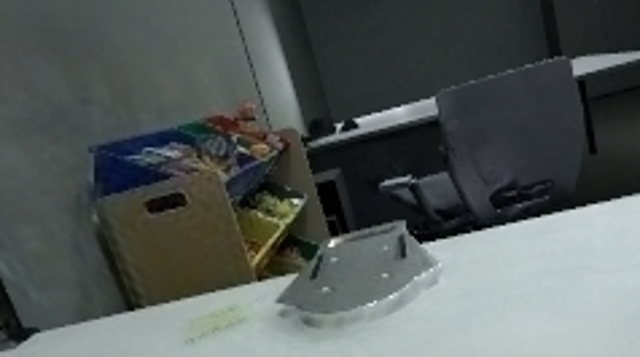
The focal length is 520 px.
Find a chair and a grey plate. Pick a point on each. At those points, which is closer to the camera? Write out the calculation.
Chair: pixel (490, 124), depth ≈ 152.0 cm
Grey plate: pixel (388, 261), depth ≈ 62.4 cm
Comparison: 62.4 < 152.0
Answer: grey plate
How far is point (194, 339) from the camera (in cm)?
61.0
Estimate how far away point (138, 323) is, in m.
0.721
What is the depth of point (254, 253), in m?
1.291
